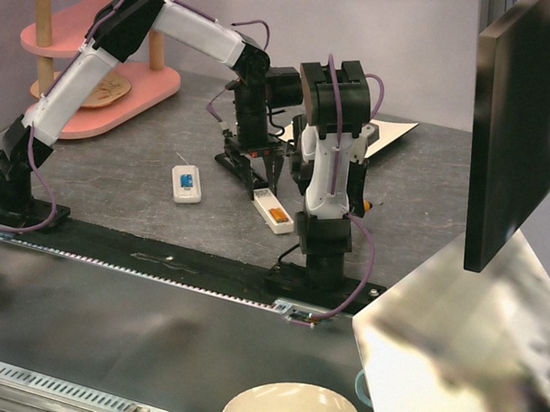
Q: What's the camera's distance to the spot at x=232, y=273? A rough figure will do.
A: 10 feet
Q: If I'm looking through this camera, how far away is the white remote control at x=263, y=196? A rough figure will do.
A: 11 feet
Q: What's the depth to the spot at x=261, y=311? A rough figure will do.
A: 10 feet
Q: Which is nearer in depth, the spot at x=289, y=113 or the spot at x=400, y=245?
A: the spot at x=400, y=245
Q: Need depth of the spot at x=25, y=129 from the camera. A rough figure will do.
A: 10 feet
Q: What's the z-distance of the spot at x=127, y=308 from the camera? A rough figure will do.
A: 10 feet
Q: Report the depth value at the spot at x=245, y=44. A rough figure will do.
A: 11 feet
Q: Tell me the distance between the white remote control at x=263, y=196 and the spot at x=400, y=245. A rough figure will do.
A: 1 foot
